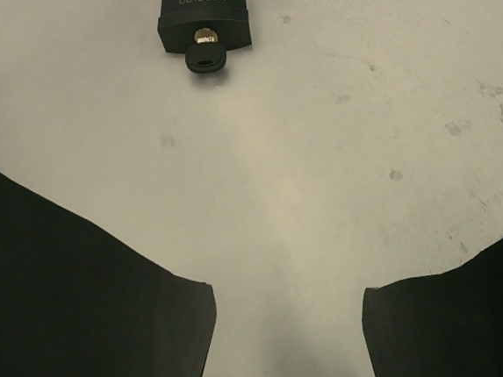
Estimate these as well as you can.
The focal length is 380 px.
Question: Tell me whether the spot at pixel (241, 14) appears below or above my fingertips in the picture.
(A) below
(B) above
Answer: B

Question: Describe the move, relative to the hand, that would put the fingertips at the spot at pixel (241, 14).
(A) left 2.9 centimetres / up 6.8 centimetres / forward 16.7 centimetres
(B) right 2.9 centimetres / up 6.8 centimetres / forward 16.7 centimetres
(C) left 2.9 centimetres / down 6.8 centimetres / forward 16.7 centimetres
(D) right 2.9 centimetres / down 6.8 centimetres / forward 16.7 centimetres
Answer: A

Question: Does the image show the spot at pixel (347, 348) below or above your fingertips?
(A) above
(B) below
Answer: B

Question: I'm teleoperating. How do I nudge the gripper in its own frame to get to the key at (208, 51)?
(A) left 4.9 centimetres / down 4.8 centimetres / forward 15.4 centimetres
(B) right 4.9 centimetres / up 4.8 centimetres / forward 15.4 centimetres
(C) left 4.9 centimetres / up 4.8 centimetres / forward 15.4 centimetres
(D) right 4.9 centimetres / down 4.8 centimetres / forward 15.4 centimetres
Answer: C

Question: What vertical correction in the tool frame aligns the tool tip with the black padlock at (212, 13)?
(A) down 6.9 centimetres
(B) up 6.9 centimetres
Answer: B

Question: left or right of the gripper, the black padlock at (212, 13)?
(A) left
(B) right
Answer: A

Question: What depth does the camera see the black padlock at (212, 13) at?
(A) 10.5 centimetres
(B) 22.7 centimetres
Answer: B

